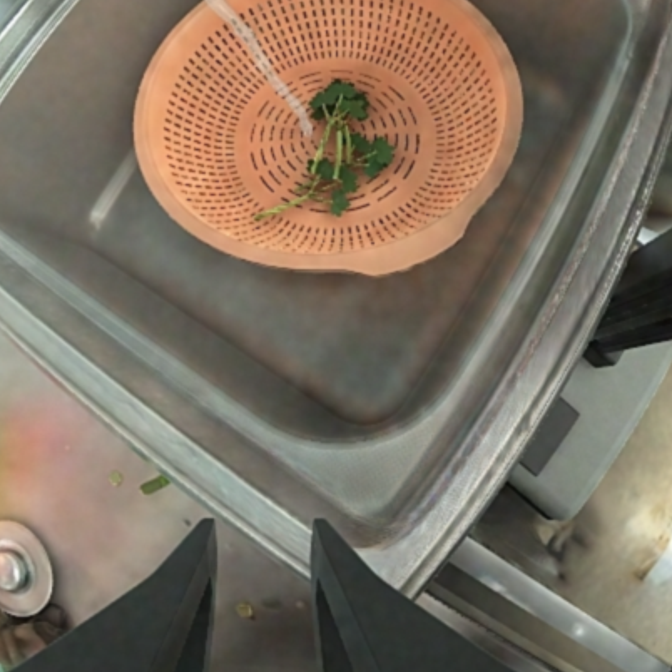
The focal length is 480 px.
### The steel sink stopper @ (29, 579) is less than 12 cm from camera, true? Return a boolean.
false

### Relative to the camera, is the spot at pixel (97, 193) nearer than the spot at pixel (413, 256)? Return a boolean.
false

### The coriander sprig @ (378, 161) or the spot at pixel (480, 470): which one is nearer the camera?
spot at pixel (480, 470)

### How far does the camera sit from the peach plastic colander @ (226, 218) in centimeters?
36.8

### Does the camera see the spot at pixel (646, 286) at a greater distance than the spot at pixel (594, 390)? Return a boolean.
false

